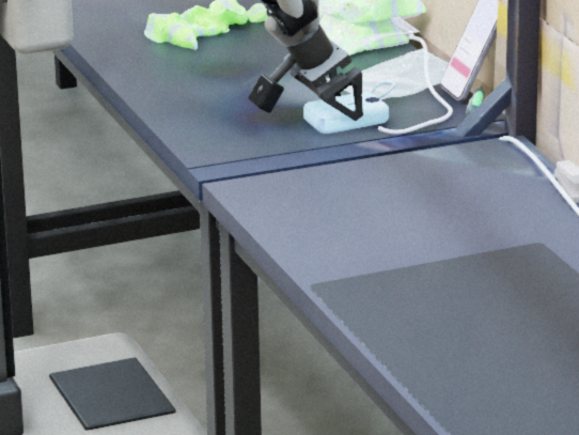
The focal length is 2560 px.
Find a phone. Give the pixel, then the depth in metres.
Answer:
[483, 33], 3.679 metres

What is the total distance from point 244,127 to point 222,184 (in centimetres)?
20.5

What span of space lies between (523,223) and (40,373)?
3.681 feet

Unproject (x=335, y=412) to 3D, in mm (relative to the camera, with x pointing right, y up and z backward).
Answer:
(80, -336, -4422)

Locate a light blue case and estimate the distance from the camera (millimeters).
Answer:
[318,112], 3596 millimeters

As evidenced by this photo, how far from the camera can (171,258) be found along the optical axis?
501.8cm

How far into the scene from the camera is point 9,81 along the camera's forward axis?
177.57 inches

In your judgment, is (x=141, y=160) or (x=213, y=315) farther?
(x=141, y=160)

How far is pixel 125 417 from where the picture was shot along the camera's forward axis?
3.978 meters

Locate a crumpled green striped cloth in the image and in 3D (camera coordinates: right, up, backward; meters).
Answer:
[182, 34], at (-0.165, 0.281, -3.930)

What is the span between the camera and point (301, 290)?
3130 millimetres

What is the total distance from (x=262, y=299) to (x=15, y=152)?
58.3cm

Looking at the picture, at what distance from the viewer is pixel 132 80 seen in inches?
149.63

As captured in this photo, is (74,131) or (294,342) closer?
(294,342)

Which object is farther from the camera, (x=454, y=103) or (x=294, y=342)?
(x=294, y=342)

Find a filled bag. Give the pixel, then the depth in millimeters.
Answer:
(362,8), 3862 millimeters

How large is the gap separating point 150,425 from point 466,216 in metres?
0.847

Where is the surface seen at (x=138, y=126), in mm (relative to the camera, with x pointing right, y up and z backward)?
(-218, 131, -3677)

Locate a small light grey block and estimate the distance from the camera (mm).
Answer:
(574,185), 3384 mm

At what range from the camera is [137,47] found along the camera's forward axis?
12.901ft

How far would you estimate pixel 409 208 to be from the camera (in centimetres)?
334.8

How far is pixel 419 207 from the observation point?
3351 mm
